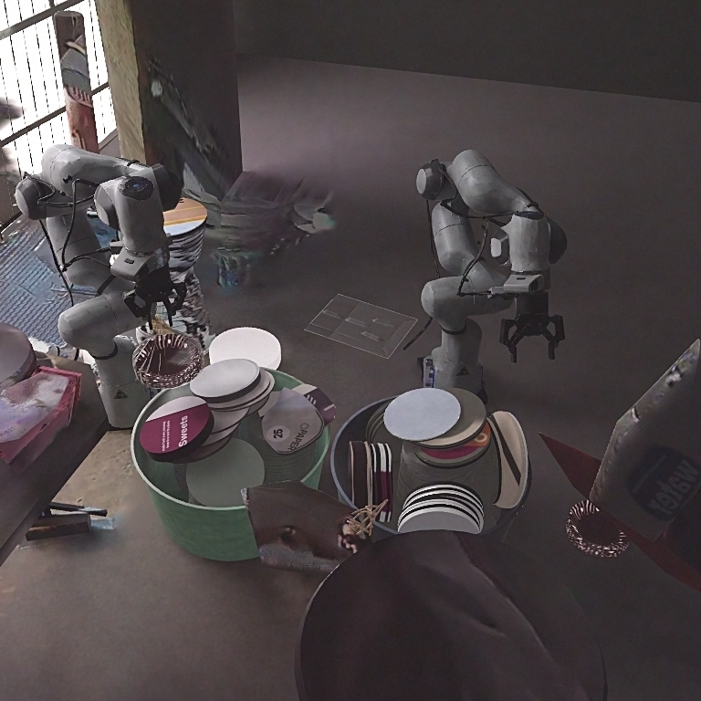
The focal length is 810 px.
* **the pink box seen at (52,391) camera range:** 1.4 m
* **the clear flat sheet seen at (390,330) depth from viewpoint:** 2.6 m
* **distance from the clear flat sheet seen at (390,330) to the pink box seen at (52,391):** 1.4 m
* **estimated depth of point (447,470):** 1.8 m
* **spatial distance point (699,527) to point (235,455):** 1.2 m
